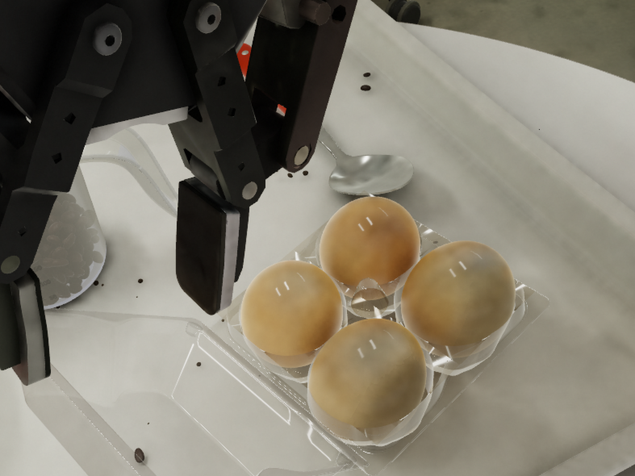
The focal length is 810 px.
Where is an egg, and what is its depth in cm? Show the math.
Pixel: (372, 391)
Edges: (330, 415), (412, 333)
Apparent size = √((412 − 330)² + (415 − 333)²) = 116 px
Actual size ≈ 4.5 cm
Distance = focal length × actual size ÷ apparent size = 810 × 4.5 ÷ 116 = 31.4 cm
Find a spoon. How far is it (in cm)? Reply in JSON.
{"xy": [353, 180], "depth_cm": 45.0}
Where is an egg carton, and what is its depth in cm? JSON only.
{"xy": [174, 436], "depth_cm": 31.5}
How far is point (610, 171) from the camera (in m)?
0.427
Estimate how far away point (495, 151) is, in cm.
42.5
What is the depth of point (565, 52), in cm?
154.5
